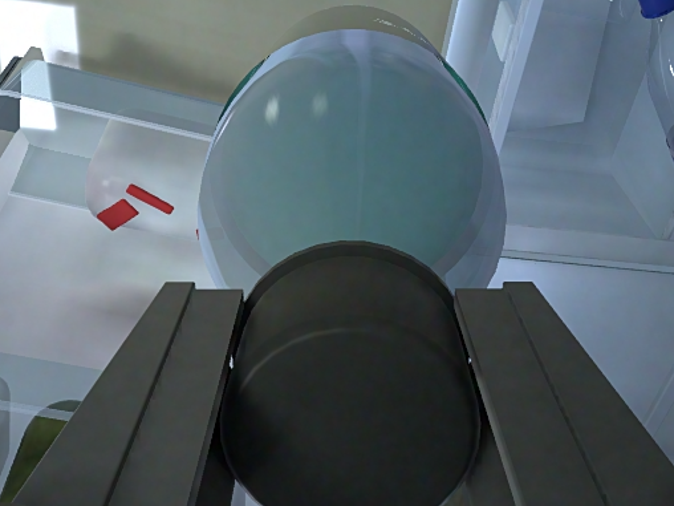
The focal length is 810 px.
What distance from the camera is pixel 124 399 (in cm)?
9.3

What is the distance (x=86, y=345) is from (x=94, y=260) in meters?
0.121

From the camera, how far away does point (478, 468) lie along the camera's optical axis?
0.356 ft

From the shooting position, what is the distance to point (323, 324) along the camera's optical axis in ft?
0.333

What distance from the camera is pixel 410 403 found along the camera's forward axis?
104 mm

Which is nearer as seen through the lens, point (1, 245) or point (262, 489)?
point (262, 489)

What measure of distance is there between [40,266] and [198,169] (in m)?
0.186

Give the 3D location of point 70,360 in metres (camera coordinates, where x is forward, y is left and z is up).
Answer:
(0.729, 0.241, -0.097)

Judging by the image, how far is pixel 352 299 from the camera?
10.6 cm

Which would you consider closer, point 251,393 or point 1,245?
point 251,393

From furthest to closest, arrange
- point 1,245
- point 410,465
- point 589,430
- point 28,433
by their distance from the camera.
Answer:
point 1,245 > point 28,433 > point 410,465 > point 589,430

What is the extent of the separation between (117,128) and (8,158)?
14.0cm

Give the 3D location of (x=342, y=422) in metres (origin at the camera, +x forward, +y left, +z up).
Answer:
(0.105, -0.001, -0.022)

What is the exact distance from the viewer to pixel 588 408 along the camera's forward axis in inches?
3.57

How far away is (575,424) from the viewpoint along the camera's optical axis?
0.288ft

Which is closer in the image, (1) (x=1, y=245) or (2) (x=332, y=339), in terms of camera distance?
(2) (x=332, y=339)

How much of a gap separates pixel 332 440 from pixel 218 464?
0.052 feet

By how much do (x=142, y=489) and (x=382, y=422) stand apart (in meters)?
0.036

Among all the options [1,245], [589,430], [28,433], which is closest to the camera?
[589,430]

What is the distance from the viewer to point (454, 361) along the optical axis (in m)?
0.104

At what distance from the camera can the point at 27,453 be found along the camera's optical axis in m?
0.538

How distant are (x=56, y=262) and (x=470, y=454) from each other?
77.5 cm

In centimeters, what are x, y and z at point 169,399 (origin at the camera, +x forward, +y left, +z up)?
(9.4, 2.0, -1.7)
